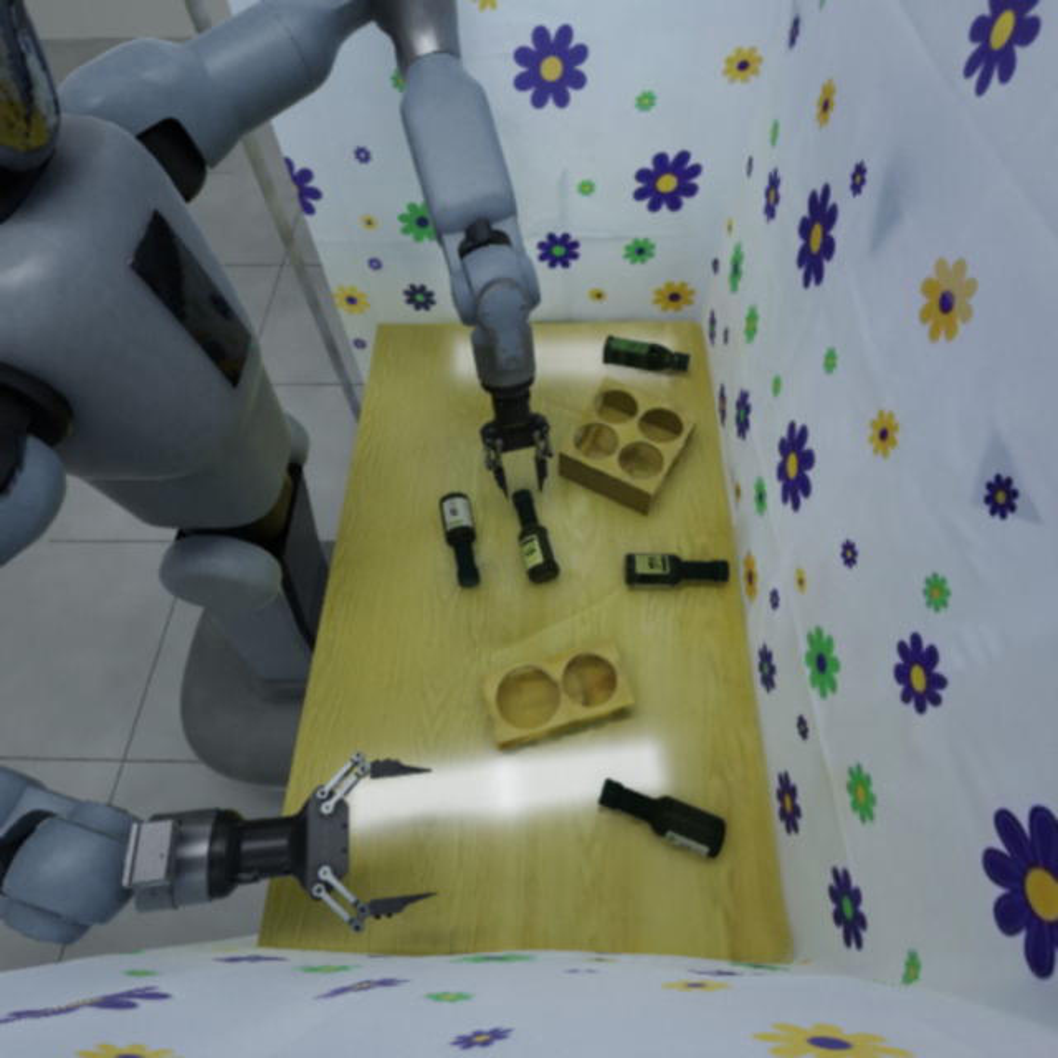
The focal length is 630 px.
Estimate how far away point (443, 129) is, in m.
0.67
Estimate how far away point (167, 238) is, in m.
0.53
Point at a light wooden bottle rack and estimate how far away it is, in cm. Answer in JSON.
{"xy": [622, 432], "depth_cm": 97.6}
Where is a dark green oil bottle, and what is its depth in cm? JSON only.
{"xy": [546, 559], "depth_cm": 89.0}
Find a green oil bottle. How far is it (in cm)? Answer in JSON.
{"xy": [640, 354], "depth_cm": 108.6}
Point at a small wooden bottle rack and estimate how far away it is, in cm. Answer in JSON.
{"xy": [552, 688], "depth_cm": 84.1}
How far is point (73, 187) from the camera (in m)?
0.47
